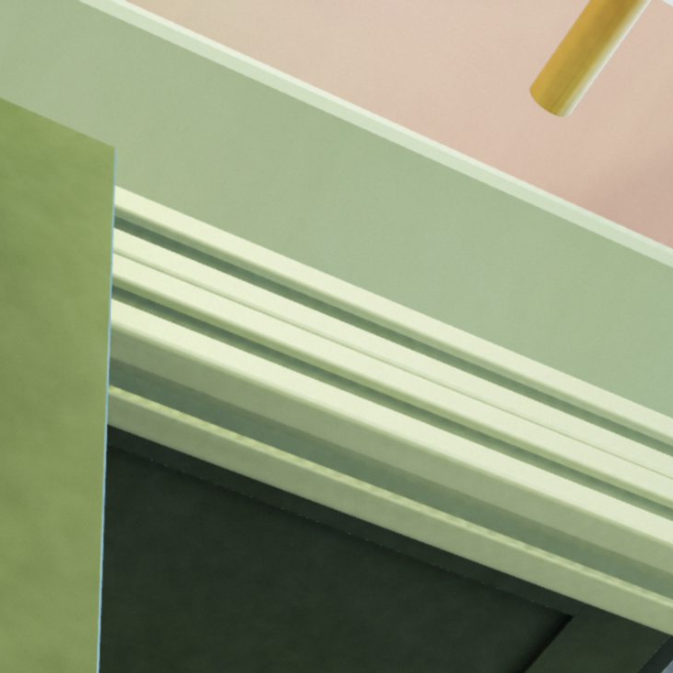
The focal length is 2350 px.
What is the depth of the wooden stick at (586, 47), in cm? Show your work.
Physical span: about 1.5 cm
Edges: (566, 33), (606, 61)
Span in the image = sqrt((606 - 566)^2 + (61 - 33)^2) = 49 px
Distance = focal length * physical span / span in the image = 2350 * 1.5 / 49 = 71.9 cm
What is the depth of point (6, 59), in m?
0.596
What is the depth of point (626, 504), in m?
0.422
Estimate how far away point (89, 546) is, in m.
0.321
